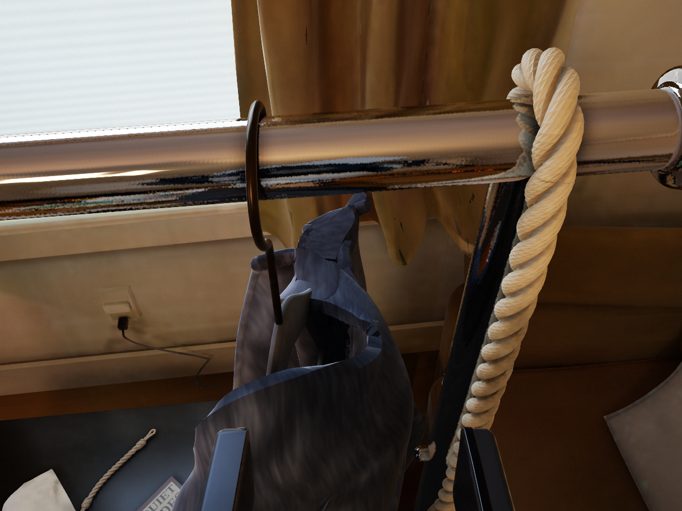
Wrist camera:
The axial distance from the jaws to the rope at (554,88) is 6.0 cm.
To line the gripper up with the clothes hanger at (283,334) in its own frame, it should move 2.3 cm left and 3.1 cm down.
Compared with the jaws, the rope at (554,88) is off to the right.
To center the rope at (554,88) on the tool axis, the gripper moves 5.0 cm right and 6.3 cm up.
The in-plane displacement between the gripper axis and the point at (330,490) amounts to 0.6 cm left and 5.9 cm down.
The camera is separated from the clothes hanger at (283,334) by 22.4 cm.
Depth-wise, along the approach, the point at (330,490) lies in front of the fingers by 3.9 cm.
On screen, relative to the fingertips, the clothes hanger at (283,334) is higher.
